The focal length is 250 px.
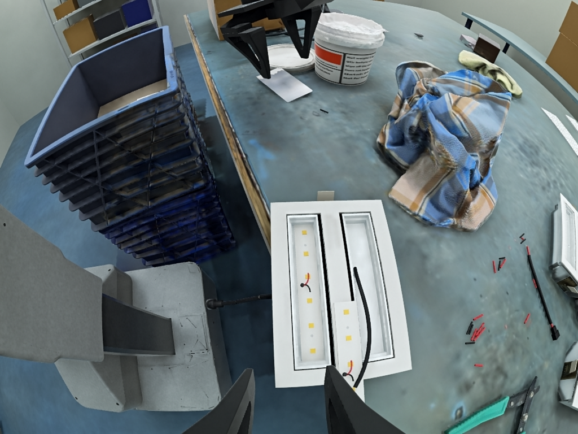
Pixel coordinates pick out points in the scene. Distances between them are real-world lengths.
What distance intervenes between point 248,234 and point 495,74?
44.38 inches

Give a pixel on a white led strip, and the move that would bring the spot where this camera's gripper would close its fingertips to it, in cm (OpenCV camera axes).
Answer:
[351, 346], offset (4.5, 2.2, 6.5)

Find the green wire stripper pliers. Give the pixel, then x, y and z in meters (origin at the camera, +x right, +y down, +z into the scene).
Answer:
(463, 426), at (0.167, 0.199, 0.139)

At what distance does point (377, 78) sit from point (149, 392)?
104.4 centimetres

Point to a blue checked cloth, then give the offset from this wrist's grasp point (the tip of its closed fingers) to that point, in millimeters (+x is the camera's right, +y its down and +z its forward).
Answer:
(447, 114), offset (167, -179, 115)

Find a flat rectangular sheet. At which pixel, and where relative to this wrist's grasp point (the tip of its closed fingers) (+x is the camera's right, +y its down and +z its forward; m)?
(284, 88), offset (-0.008, -0.281, 0.276)

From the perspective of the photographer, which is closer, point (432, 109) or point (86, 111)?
point (432, 109)

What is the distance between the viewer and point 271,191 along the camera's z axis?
277mm

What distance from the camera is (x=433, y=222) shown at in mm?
250

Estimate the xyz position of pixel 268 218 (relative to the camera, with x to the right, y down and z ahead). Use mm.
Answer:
(-21, 1, 260)

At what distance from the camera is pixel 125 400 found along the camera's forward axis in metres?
0.480

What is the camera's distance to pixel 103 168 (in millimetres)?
492

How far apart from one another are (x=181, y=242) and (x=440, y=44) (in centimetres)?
116.6

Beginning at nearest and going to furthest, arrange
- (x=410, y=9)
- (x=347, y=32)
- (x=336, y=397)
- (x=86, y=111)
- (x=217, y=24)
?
(x=336, y=397) → (x=347, y=32) → (x=217, y=24) → (x=86, y=111) → (x=410, y=9)

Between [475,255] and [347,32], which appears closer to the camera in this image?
[475,255]

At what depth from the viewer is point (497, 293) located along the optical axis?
0.704 ft

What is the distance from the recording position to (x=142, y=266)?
1.038m

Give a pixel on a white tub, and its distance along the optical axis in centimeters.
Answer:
(341, 64), 35.4 centimeters

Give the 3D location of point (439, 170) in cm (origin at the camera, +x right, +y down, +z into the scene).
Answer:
(17.5, -5.3, 25.3)

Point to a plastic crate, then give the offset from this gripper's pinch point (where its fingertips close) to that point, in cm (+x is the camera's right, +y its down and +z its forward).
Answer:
(139, 151), offset (-35.2, -22.7, 41.0)

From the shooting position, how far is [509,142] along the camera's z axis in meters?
0.352

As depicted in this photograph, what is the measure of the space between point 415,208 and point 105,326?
56.6 centimetres

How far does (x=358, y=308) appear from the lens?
0.189 m
